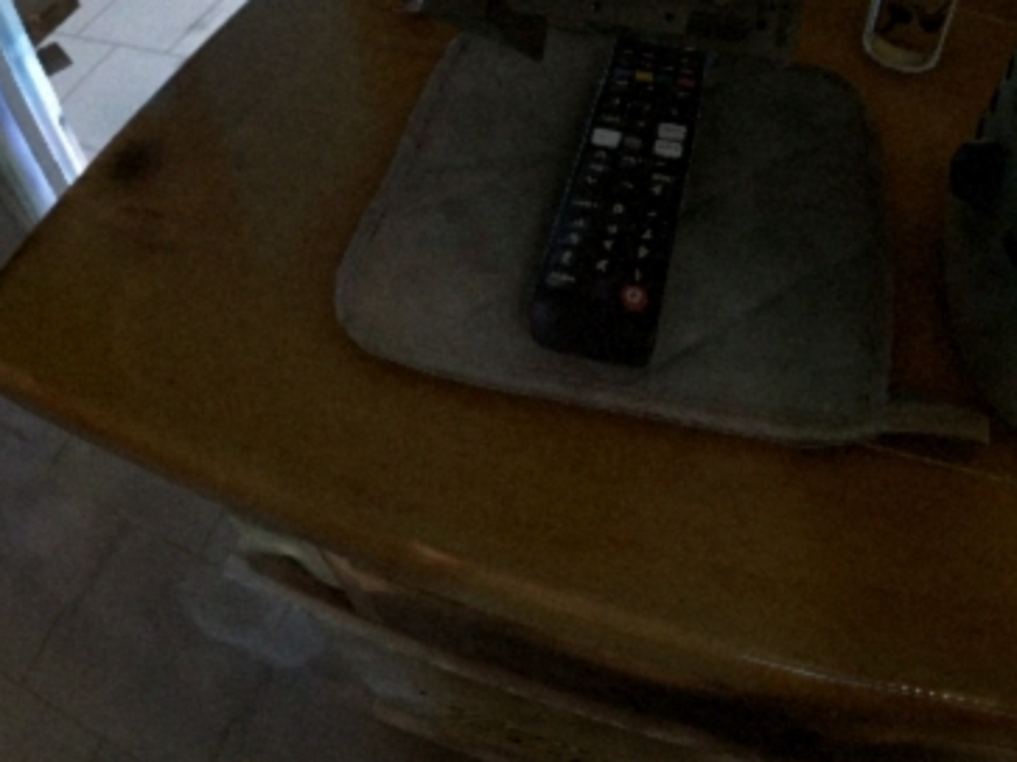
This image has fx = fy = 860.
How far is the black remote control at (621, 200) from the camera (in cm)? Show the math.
Physical size ≈ 4.2 cm
Edge pixels: (566, 189), (680, 212)
Size in the image = √((680 - 566)² + (212 - 189)²) = 116 px
Distance = focal length × physical size / size in the image = 860 × 4.2 / 116 = 31.1 cm
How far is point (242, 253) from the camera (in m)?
0.339
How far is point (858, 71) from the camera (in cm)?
41.9
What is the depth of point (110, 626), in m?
1.050
